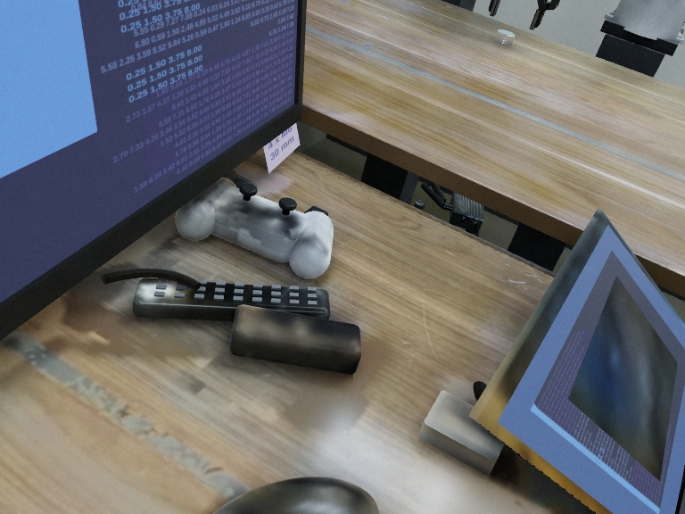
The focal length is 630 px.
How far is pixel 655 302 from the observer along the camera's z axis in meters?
0.62

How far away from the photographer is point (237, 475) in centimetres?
43.8

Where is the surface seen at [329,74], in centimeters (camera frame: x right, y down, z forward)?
(-1.9, -26.4, 91.3)

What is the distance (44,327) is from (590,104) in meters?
0.90

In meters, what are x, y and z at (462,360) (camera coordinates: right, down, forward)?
(0.110, 0.095, 0.576)

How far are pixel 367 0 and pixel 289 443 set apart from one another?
1.04 meters

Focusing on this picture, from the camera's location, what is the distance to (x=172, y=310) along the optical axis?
0.53 metres

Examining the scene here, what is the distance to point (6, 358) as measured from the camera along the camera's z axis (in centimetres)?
47.6

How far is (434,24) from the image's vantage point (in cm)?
123.4

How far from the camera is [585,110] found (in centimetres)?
102.0

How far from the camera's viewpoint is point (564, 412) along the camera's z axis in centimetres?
44.6

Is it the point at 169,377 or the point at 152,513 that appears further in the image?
the point at 169,377

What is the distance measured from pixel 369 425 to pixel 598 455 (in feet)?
0.55

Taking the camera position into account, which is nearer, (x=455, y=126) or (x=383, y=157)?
(x=383, y=157)

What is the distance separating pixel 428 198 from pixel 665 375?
75.67 inches

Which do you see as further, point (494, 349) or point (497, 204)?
point (497, 204)

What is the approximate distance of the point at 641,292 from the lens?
2.023 ft
